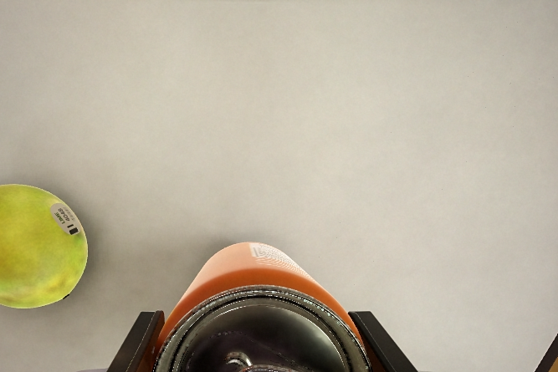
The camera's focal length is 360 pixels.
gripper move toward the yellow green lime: 0.092 m left; 0.007 m up; 0.044 m forward
